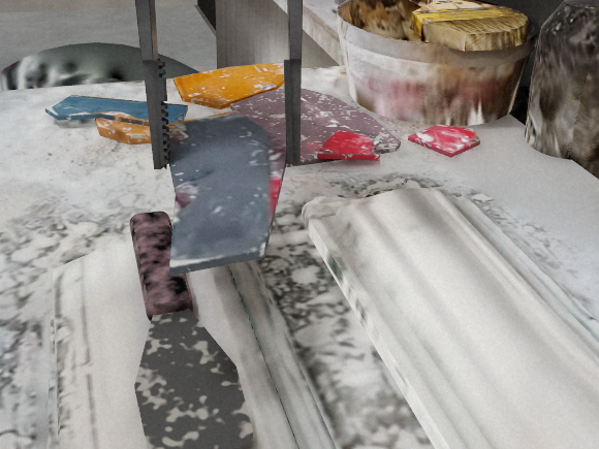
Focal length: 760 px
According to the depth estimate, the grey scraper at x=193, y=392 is 13.5 inches from the camera.
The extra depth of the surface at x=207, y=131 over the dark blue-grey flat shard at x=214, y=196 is 2.8 inches.
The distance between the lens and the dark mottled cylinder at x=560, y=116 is 24.2 inches.
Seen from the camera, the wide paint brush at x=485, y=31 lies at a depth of 24.8 inches.
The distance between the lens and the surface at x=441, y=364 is 15.1 inches.
